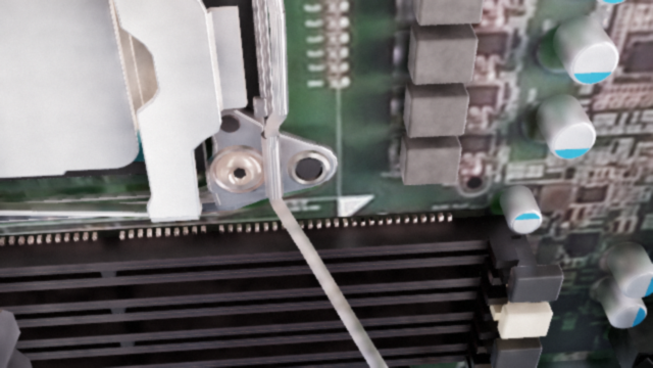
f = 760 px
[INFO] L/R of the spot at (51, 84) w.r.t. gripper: Left
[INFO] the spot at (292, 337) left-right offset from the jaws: Left 0.9 centimetres
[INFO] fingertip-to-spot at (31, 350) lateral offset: Left 6.3 centimetres
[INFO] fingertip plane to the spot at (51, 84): 3.8 centimetres
